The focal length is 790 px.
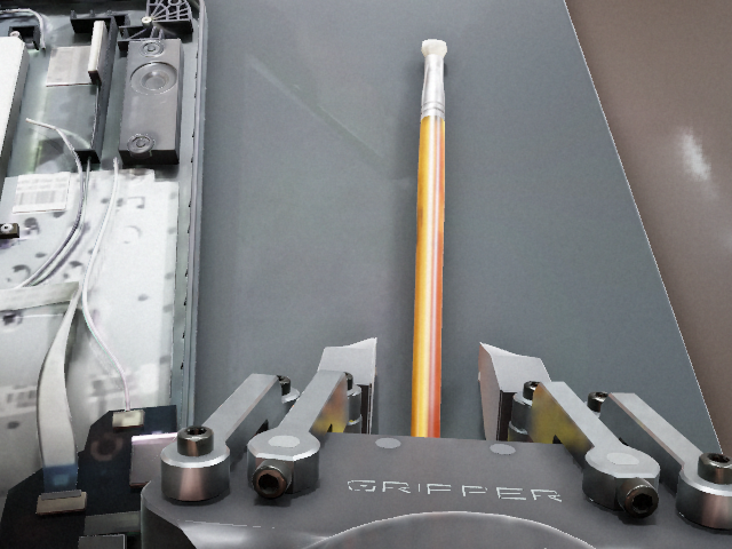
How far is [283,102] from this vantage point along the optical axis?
0.30 metres

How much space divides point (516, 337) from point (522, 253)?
1.27 inches

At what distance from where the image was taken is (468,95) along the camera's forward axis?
0.30 m

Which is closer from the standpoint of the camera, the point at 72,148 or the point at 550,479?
the point at 550,479

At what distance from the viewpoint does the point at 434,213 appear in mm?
258

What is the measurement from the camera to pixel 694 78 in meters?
0.31

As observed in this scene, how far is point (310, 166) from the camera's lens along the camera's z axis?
281 millimetres

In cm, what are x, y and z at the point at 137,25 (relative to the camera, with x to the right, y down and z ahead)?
(-8.7, -9.4, 30.4)

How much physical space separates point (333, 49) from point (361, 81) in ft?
0.07

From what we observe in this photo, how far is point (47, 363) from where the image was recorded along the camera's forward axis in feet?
0.73

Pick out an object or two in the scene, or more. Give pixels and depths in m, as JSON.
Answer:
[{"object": "orange handled brush", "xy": [428, 299], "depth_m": 0.240}]

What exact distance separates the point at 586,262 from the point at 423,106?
81 mm

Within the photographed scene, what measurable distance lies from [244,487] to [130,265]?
0.463ft

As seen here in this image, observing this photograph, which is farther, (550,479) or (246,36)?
(246,36)

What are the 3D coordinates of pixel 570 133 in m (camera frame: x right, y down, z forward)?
(0.075, -0.052, 0.290)

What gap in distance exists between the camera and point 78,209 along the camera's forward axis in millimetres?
255

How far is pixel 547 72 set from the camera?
12.13 inches

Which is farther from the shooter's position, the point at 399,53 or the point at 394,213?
the point at 399,53
